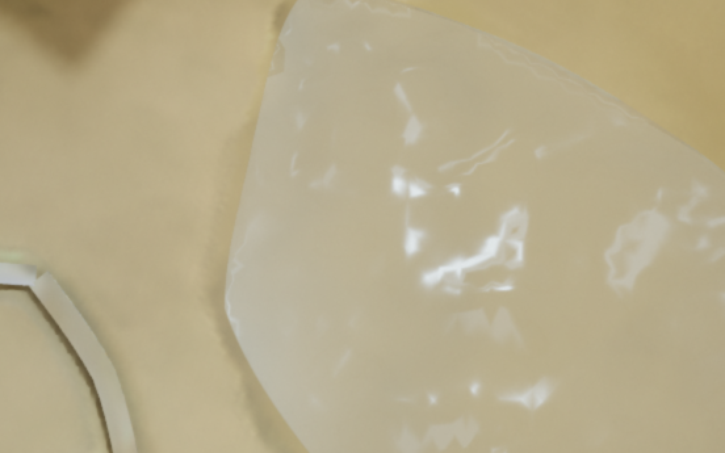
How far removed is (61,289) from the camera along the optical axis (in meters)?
1.003

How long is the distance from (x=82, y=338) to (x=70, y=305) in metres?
0.016

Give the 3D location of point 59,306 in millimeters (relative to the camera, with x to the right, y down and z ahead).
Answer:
(-138, 37, 1003)

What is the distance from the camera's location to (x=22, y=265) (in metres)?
1.006

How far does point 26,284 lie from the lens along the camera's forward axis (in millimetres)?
1004

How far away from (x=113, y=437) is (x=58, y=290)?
0.235 feet

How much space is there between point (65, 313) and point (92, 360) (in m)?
0.025

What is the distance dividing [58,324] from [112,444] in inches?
2.36

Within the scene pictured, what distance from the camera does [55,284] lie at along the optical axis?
100.3cm

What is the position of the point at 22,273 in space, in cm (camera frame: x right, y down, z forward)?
(-15.5, 2.2, 100.5)

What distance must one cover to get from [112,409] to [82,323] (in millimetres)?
41

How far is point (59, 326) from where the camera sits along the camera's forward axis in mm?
1003

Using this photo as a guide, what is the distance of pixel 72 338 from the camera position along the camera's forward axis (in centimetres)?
100.2

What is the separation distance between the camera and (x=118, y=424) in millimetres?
997

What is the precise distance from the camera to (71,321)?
1.002 m

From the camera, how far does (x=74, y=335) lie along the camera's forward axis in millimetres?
1002

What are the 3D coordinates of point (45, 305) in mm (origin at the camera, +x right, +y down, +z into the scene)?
(-145, 36, 1004)
